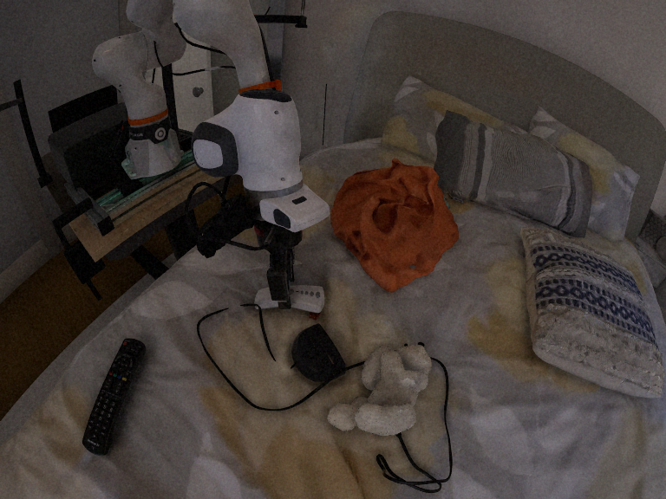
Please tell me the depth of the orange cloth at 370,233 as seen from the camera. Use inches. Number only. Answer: 22.6
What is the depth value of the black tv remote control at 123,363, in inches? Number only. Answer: 14.4
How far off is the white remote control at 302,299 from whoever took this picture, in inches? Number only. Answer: 20.4
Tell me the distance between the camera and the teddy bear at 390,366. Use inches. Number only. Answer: 15.9
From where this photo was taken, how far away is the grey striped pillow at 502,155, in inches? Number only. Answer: 33.2
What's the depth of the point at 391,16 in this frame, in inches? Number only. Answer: 43.9
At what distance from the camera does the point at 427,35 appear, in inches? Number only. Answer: 42.7
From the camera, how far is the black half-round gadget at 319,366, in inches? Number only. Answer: 17.0
